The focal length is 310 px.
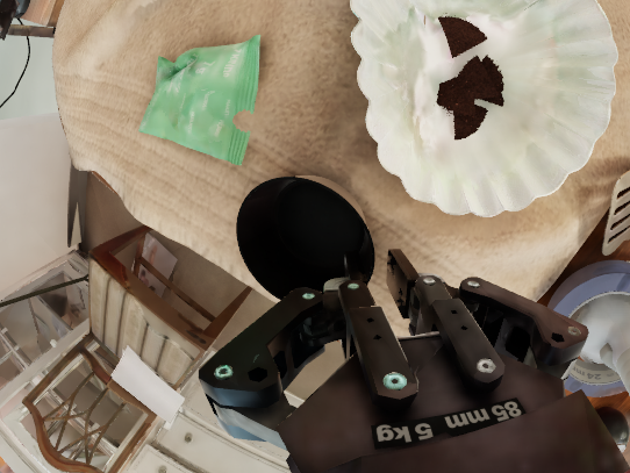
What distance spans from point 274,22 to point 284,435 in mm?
219

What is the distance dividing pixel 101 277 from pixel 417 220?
98.1 centimetres

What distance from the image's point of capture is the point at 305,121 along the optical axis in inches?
7.57

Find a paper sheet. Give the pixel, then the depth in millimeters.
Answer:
[129, 372], 931 millimeters

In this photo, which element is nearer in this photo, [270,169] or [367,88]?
[367,88]

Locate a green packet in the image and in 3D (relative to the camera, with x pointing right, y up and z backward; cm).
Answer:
(202,117), at (-7.7, 8.0, -19.4)

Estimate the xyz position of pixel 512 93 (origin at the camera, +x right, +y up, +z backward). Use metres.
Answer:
(0.113, 0.084, -0.143)

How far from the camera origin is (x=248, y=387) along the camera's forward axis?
74 mm

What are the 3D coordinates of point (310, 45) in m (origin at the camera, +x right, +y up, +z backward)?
(-0.004, 0.122, -0.174)

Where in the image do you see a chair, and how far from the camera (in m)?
[151, 322], 0.831 m

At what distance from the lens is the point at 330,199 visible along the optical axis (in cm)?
20.2

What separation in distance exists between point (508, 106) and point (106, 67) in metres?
0.321

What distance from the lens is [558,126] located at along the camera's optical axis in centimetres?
11.9

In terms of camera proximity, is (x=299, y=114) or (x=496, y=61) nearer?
(x=496, y=61)

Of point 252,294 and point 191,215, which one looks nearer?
point 191,215

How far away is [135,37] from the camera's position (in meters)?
0.198

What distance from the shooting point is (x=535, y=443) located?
0.106 feet

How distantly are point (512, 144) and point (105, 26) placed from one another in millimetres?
323

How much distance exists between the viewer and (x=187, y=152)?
8.70 inches

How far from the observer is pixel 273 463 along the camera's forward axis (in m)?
1.040
